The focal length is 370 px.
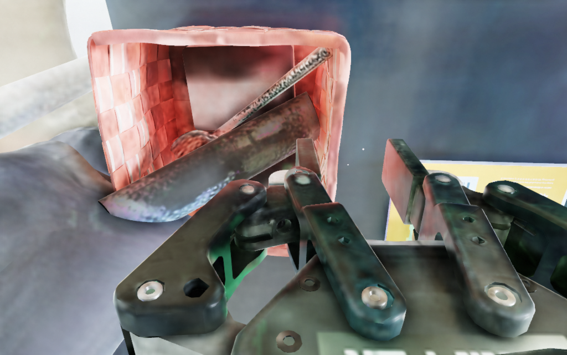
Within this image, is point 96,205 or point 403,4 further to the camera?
point 403,4

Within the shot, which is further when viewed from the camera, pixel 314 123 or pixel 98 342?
pixel 314 123

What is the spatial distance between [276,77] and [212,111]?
54 millimetres

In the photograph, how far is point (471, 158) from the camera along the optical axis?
287mm

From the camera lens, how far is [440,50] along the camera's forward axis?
9.96 inches

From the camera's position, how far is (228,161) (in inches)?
9.39

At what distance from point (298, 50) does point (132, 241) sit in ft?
0.534

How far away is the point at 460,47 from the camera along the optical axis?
25.1cm

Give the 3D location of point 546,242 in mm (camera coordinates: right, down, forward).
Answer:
(81, 20, 116)

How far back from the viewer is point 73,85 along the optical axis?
15.12 inches

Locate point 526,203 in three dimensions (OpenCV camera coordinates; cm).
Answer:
(7.3, 0.8, 11.3)

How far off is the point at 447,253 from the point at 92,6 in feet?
2.341

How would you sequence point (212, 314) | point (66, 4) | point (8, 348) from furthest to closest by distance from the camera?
point (66, 4) → point (8, 348) → point (212, 314)

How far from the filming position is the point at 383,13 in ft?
0.806

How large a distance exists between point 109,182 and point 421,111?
0.723 ft

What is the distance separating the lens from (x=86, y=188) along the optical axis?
0.721 feet

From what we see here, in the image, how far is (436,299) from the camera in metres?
0.083
